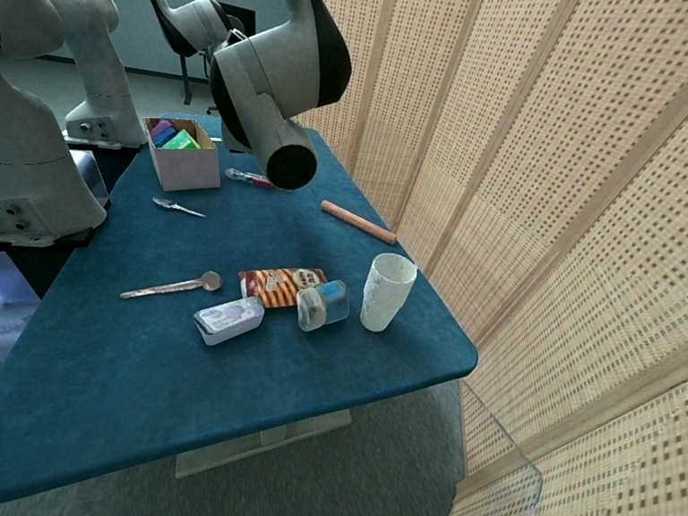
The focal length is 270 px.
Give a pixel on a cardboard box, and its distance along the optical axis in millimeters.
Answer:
(194,174), 762 millimeters

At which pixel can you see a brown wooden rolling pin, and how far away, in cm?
(336, 210), 80.3 cm

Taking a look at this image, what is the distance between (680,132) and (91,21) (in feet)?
4.630

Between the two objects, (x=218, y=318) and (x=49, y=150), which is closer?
(x=218, y=318)

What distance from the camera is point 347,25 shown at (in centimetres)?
156.3

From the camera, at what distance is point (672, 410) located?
418mm

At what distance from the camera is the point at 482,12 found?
1.194 meters

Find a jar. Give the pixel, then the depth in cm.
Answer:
(339, 299), 47.0 cm

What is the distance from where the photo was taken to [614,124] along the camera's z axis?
75.6cm

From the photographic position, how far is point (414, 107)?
1.559 m

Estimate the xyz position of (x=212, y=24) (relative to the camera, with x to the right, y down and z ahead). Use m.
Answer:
(-0.363, -0.646, 0.758)

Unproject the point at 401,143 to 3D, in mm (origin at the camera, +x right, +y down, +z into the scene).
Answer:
(356, -704, 1687)

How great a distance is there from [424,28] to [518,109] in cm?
73.7

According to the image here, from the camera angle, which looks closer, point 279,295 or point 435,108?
point 279,295

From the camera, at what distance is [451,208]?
1393 millimetres

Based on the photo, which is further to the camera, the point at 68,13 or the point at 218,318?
the point at 68,13

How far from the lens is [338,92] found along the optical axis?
0.360 meters

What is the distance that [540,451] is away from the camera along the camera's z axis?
668 millimetres

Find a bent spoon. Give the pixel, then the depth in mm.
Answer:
(208, 282), 528 mm

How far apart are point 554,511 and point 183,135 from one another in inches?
47.16

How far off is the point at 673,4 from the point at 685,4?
2.7 centimetres
